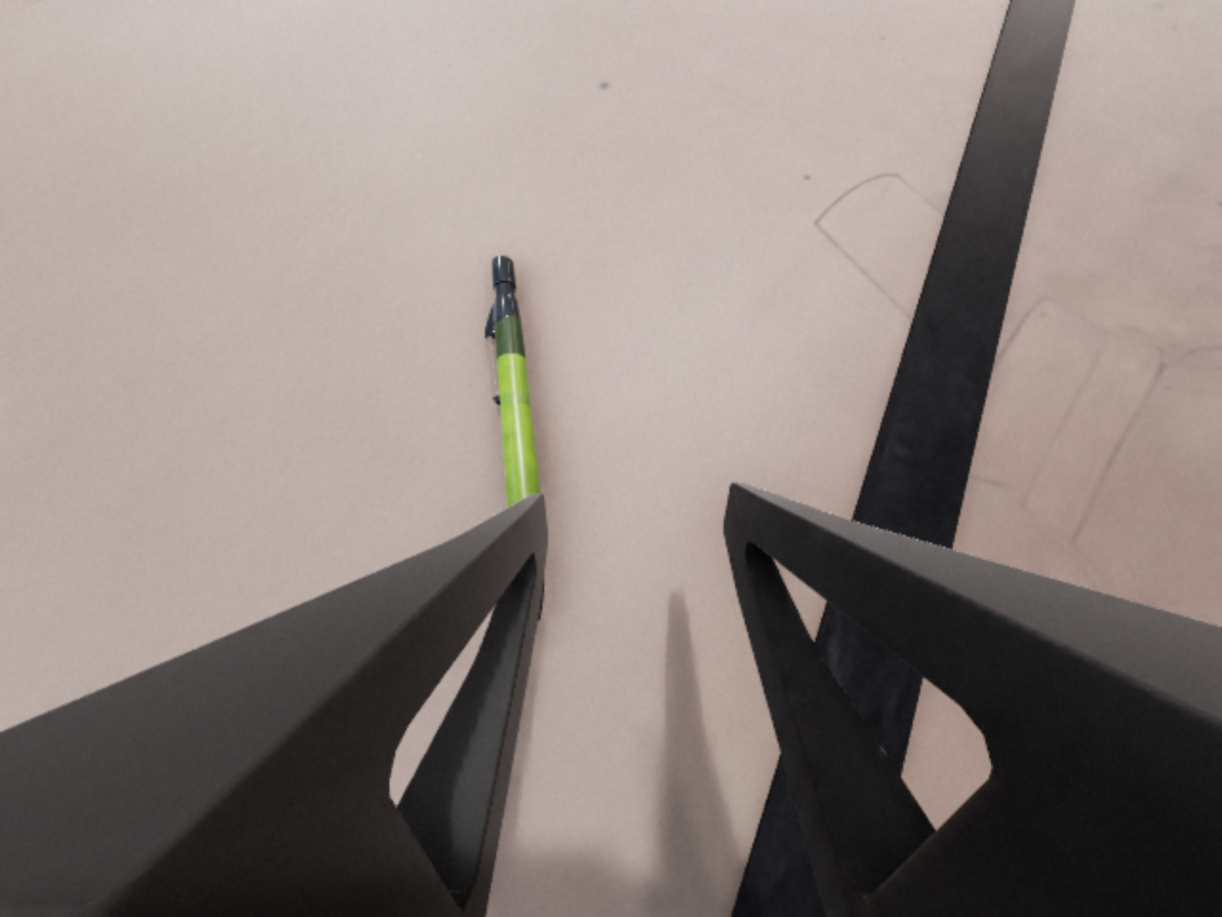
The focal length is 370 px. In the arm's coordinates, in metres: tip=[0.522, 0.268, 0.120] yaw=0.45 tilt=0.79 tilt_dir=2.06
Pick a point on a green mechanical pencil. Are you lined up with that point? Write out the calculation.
Green mechanical pencil: at (501, 346)
Going straight down, the gripper lands at: (632, 530)
Error right in the image ≈ -0.050 m
Error up in the image ≈ 0.071 m
Image right, in the arm's axes = (cos(yaw), sin(yaw)) = (cos(0.45), sin(0.45)) = (0.900, 0.435)
Image up, in the arm's axes = (-sin(yaw), cos(yaw)) = (-0.435, 0.900)
Move = error right × image right + error up × image up = -0.050 × (0.900, 0.435) + 0.071 × (-0.435, 0.900) = (-0.076, 0.042) m
New position = tip + move = (0.522, 0.268) + (-0.076, 0.042) = (0.446, 0.310) m
Distance to move = √((-0.076)² + 0.042²) = 0.087 m
Lined up (within 0.02 m)? 0.087 ≥ 0.02, so no
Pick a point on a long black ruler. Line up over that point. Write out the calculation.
Long black ruler: at (980, 262)
Going straight down, the gripper lands at: (632, 530)
Error right in the image ≈ 0.151 m
Error up in the image ≈ 0.112 m
Image right, in the arm's axes = (cos(yaw), sin(yaw)) = (cos(0.45), sin(0.45)) = (0.900, 0.435)
Image up, in the arm's axes = (-sin(yaw), cos(yaw)) = (-0.435, 0.900)
Move = error right × image right + error up × image up = 0.151 × (0.900, 0.435) + 0.112 × (-0.435, 0.900) = (0.087, 0.166) m
New position = tip + move = (0.522, 0.268) + (0.087, 0.166) = (0.609, 0.434) m
Distance to move = √(0.087² + 0.166²) = 0.187 m
Lined up before the move (within 0.02 m)? 0.187 ≥ 0.02, so no
